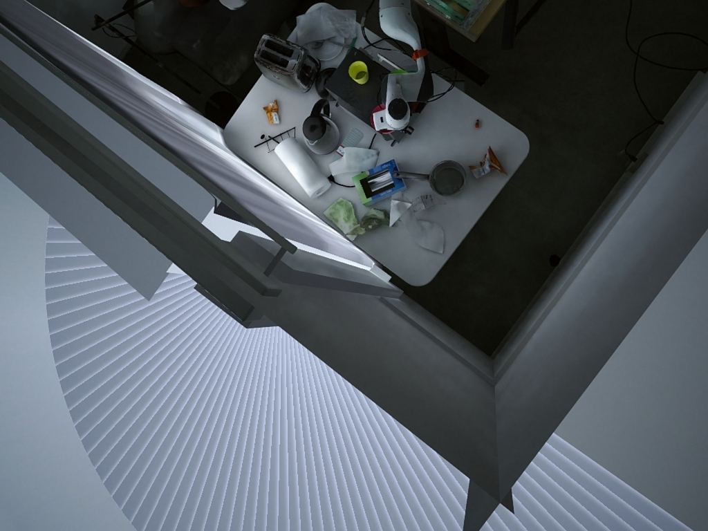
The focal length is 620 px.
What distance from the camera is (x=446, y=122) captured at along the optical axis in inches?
105.77

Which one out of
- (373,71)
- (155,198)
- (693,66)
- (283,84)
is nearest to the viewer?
(155,198)

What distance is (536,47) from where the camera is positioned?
132.34 inches

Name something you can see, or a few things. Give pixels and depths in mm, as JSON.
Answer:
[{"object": "translucent sheet", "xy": [432, 235], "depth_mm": 2653}, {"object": "white paper", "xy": [369, 160], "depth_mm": 2732}, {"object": "metal pot", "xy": [449, 177], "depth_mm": 2666}, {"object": "green cloth", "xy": [348, 221], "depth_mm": 2720}, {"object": "paper towel roll", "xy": [310, 171], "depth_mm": 2696}, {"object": "silver toaster", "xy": [292, 66], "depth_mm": 2662}]

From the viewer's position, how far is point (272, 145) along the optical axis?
2854 millimetres

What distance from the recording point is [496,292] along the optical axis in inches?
130.61

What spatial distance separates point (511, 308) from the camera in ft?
10.809

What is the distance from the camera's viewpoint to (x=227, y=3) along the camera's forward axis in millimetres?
2335

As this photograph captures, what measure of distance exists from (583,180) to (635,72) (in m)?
0.611

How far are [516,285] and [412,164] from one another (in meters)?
1.007

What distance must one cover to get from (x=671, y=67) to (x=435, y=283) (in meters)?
1.636

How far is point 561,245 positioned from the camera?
3.262 metres

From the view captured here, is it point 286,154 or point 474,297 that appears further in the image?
point 474,297

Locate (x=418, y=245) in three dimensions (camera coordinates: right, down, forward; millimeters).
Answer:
(277, -84, 2676)

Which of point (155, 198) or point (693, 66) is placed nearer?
point (155, 198)

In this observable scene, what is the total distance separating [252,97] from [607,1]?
6.416 ft

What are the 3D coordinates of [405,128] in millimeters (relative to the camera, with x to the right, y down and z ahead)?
(195, -519, 2359)

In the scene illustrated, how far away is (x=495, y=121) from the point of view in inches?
103.99
